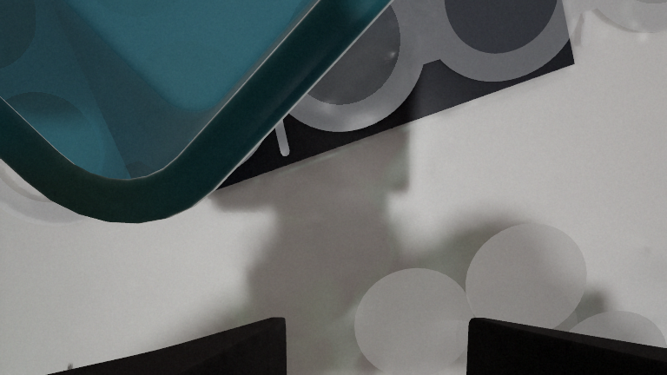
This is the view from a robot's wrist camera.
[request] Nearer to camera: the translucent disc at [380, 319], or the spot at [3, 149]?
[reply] the spot at [3, 149]
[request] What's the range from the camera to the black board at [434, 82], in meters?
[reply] 0.160 meters
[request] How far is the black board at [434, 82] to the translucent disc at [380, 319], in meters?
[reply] 0.121 meters
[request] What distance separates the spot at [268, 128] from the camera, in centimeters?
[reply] 8.0 centimeters
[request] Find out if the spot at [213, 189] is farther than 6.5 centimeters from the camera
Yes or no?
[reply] yes
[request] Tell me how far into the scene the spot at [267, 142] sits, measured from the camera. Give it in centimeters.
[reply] 16.4 centimeters
